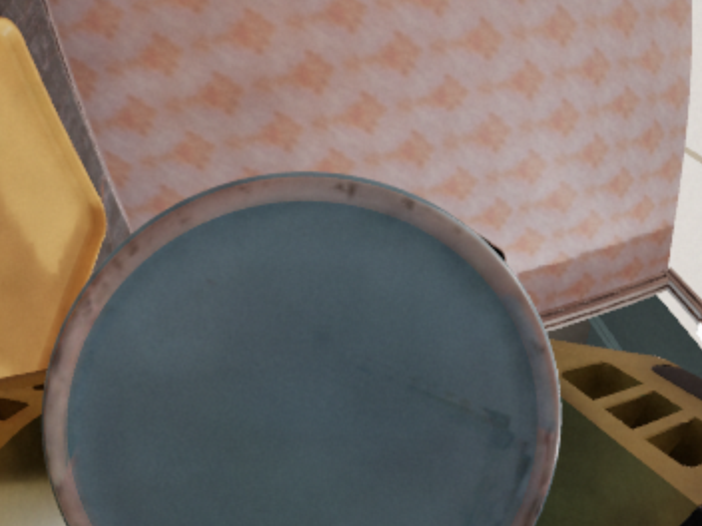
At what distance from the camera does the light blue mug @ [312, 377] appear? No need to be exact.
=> 5 centimetres
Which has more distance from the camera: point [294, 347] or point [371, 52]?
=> point [371, 52]
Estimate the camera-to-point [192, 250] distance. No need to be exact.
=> 5 centimetres
